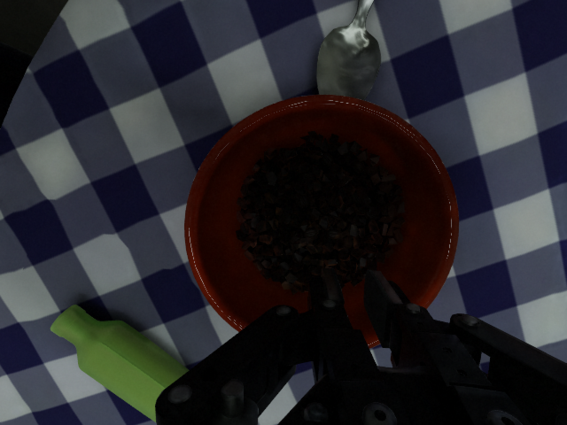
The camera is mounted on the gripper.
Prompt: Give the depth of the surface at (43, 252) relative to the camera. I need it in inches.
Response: The camera sees the surface at (43, 252) at a depth of 10.0 in.

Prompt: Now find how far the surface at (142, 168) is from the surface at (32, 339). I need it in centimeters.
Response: Measured point to point, the surface at (32, 339) and the surface at (142, 168) are 19.1 cm apart.

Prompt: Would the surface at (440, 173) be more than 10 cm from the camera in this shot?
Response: Yes.

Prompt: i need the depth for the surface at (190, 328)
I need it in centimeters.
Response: Seen from the camera, the surface at (190, 328) lies at a depth of 26.4 cm.

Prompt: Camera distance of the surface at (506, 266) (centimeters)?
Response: In this image, the depth of the surface at (506, 266) is roughly 24.1 cm.

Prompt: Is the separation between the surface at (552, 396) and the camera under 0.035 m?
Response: No.

